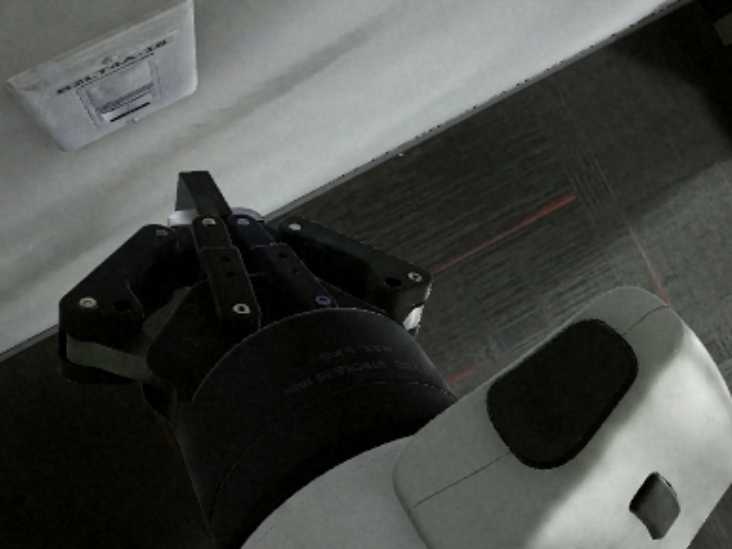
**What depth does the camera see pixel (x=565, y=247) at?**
156 centimeters

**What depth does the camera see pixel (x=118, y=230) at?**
75 centimeters

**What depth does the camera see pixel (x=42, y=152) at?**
41 centimeters

